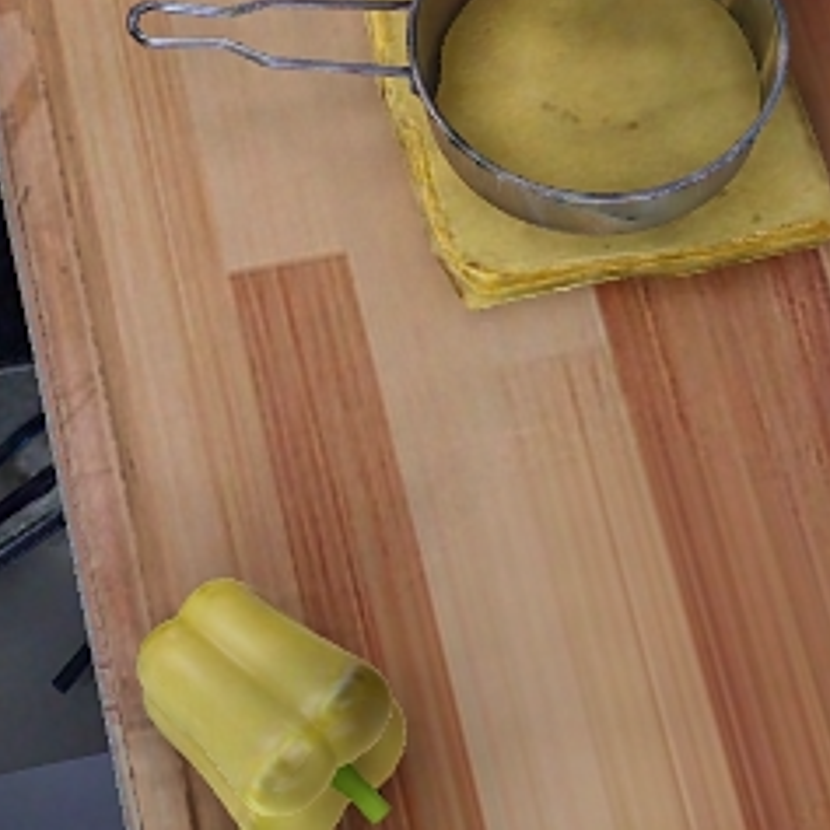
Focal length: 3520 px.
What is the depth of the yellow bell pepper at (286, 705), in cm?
86.1
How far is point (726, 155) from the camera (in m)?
0.906
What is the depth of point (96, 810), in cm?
139.5
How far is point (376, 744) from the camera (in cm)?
83.0
